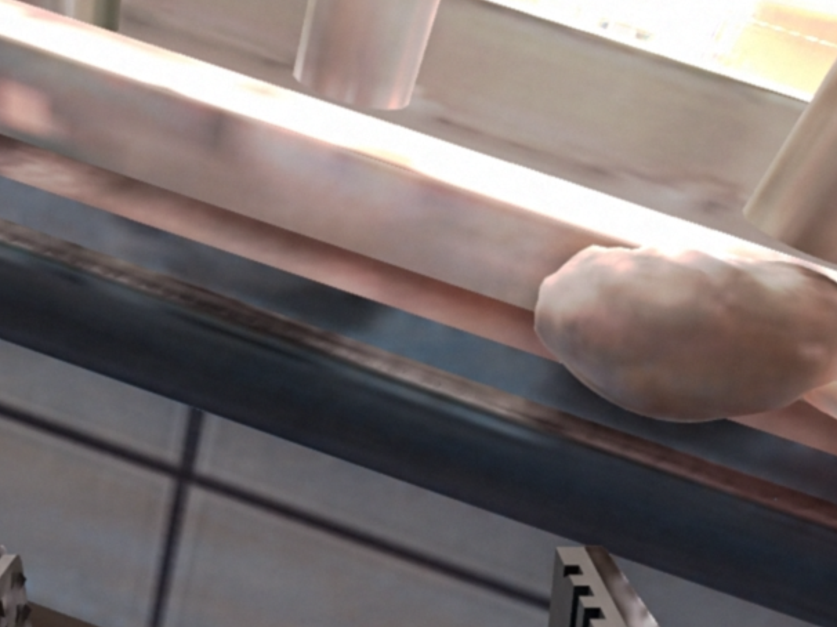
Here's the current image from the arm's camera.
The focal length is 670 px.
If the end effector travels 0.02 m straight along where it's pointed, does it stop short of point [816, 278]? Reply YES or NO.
YES.

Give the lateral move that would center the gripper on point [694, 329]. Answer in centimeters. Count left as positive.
-6.1

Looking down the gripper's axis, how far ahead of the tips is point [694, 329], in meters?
0.016

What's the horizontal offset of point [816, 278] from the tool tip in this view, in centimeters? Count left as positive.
-9.0

